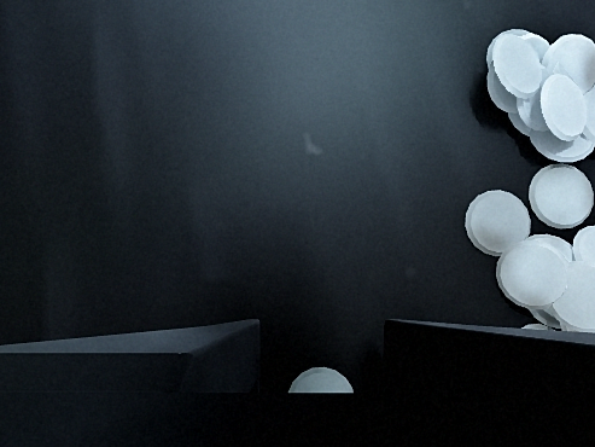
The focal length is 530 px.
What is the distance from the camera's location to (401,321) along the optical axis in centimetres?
9.8

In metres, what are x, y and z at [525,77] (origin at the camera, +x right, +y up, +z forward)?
(0.052, 0.034, 0.121)

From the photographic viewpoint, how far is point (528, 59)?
0.401 ft

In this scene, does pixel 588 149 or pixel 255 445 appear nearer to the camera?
pixel 255 445

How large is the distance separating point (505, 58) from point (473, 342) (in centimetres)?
7.7

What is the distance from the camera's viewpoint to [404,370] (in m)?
0.096

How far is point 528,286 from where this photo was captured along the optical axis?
12.8cm

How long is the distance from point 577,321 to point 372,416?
4.33 inches

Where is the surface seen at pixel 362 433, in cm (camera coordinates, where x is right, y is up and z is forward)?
(0.3, -1.1, 3.1)

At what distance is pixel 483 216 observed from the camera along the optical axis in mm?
130

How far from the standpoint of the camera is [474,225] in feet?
0.426

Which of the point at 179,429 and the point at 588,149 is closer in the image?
the point at 179,429

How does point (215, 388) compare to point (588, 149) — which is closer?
point (215, 388)

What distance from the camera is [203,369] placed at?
1.66 inches

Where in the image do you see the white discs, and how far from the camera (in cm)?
(558, 106), 12.1 cm

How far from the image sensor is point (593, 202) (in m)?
0.132
